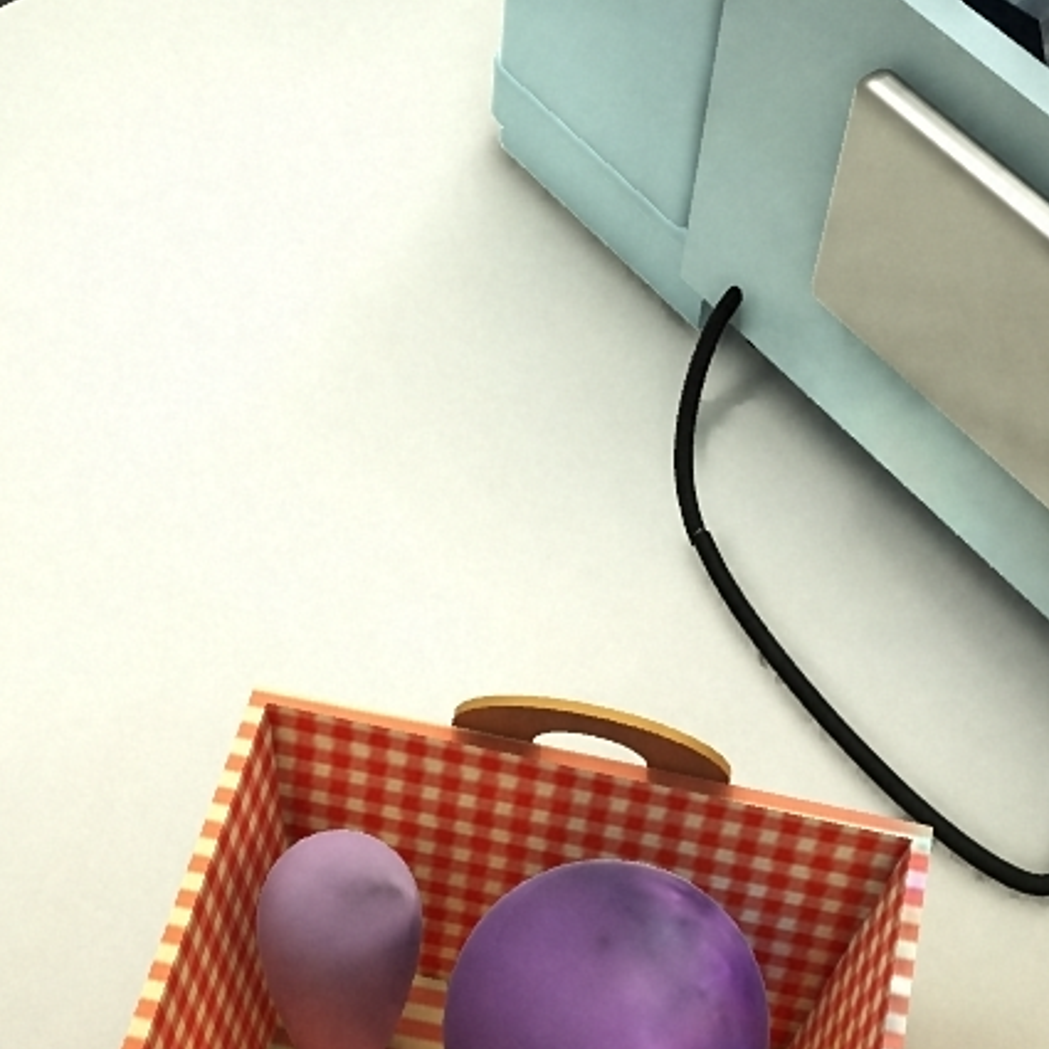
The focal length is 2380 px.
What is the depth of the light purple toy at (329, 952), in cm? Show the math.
Real size ≈ 4.2 cm
Endpoints: (259, 952), (418, 952)
Apparent size = 418 − 259 = 159 px
Depth = focal length × real size / apparent size = 2380 × 4.2 / 159 = 62.9 cm
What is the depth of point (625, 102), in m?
0.849
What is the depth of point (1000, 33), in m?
0.692
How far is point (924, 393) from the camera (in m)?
0.753
